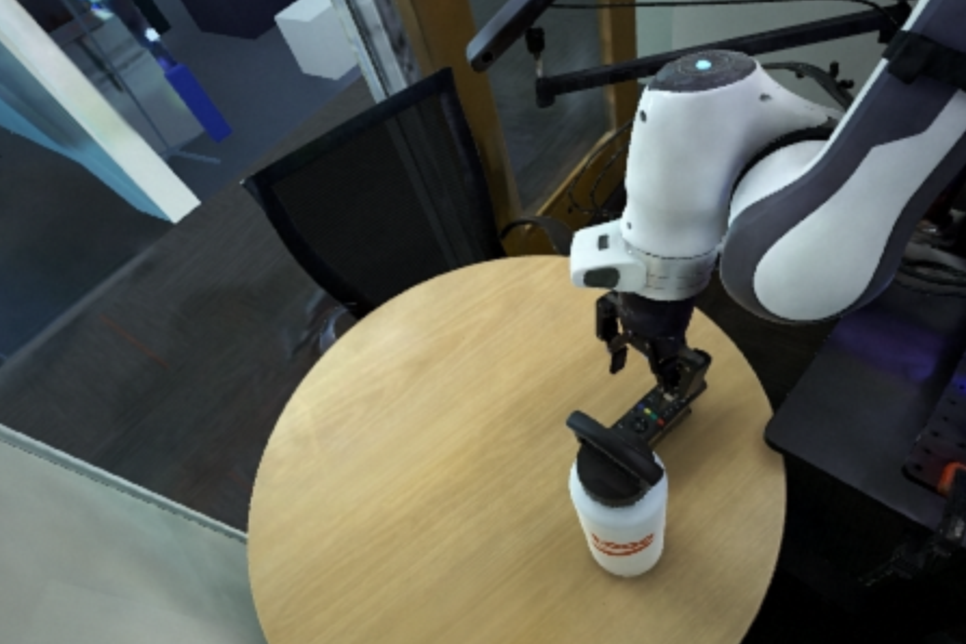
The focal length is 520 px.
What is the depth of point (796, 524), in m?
1.228
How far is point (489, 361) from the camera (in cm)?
83.2
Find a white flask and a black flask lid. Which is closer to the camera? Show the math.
White flask: pixel (619, 552), depth: about 52.4 cm
Black flask lid: pixel (616, 478), depth: about 43.8 cm
Depths: 43.8 < 52.4
Closer: black flask lid
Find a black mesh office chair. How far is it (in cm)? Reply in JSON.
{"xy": [333, 217], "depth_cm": 102.3}
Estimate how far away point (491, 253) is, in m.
1.256
